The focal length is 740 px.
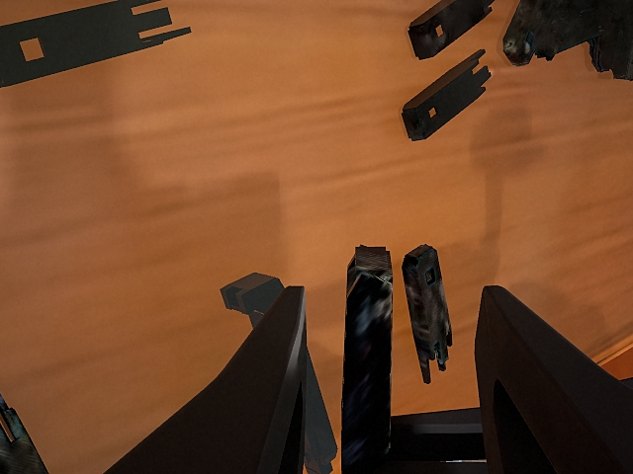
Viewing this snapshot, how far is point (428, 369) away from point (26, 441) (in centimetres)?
16.2

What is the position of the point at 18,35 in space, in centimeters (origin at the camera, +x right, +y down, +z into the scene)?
(-6.8, -4.6, 16.9)

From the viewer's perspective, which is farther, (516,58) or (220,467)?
(516,58)

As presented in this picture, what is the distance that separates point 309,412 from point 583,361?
16.1cm

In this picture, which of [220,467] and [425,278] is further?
[425,278]

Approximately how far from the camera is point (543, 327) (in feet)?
0.311

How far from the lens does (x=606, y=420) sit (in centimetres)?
7.1

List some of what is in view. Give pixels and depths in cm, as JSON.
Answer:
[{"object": "small black clip", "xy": [419, 127], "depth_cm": 26.7}]

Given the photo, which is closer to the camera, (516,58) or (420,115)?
(420,115)

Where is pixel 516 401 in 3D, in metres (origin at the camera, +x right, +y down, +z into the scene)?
(0.026, 0.021, 0.093)

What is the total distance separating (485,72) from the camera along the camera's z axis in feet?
0.949

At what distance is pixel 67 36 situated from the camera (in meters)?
0.177

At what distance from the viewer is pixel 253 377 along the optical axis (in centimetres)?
8.1

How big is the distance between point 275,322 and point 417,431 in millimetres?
68

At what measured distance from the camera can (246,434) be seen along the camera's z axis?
0.228 feet

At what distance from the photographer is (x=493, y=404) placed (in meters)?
0.106

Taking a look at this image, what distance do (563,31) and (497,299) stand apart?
0.240 meters

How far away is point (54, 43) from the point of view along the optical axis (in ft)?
0.574
